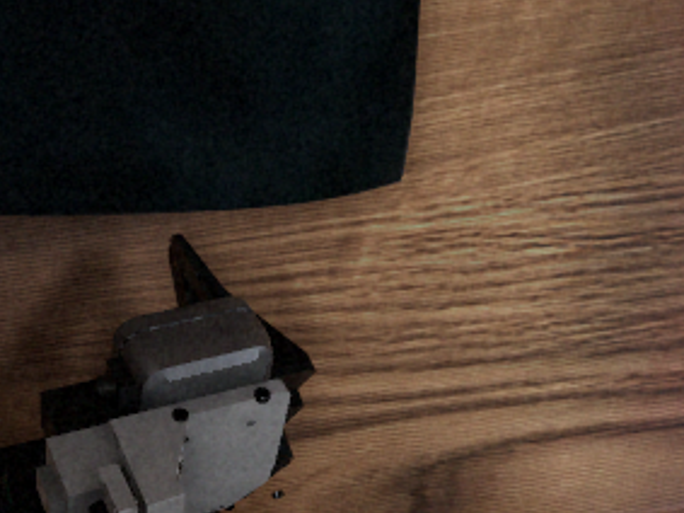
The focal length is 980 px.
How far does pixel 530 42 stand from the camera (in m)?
0.432

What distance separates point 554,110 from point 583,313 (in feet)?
0.288

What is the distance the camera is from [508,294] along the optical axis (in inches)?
17.41

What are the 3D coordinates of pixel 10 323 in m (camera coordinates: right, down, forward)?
(-0.137, 0.027, 0.390)

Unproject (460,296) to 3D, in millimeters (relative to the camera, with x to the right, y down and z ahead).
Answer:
(48, 18, 437)

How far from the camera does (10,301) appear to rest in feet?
1.278

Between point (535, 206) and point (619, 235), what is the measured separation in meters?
0.040

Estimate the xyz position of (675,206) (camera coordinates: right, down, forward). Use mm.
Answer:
(138, -20, 456)

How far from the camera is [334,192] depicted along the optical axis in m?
0.405

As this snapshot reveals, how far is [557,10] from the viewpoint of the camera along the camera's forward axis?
43.3cm

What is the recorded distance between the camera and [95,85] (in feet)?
1.119

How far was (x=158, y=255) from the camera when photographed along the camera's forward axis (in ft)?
1.322

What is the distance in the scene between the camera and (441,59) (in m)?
0.424

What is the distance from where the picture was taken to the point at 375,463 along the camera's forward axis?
0.436 meters

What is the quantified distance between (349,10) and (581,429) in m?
0.209
